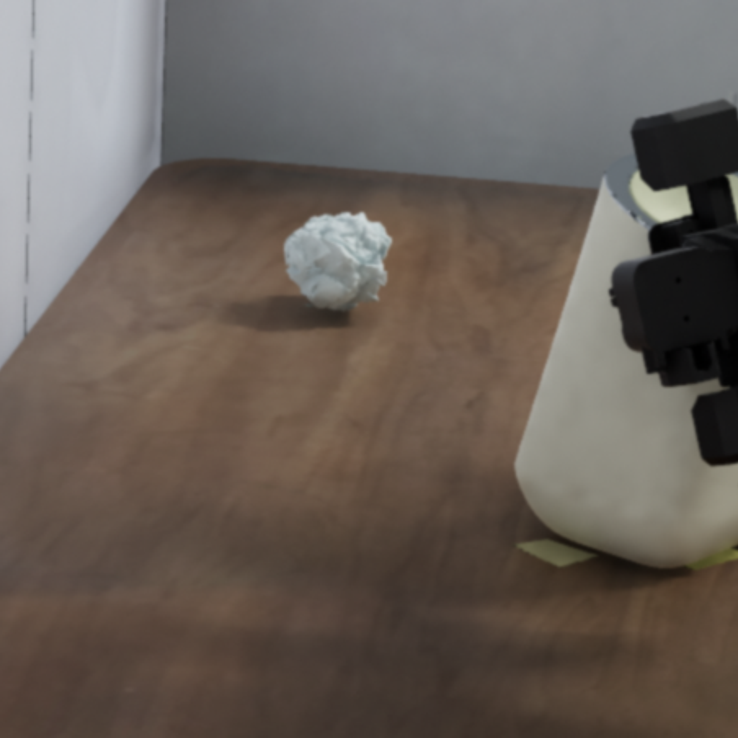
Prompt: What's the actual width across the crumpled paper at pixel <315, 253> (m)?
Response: That'd be about 0.06 m.

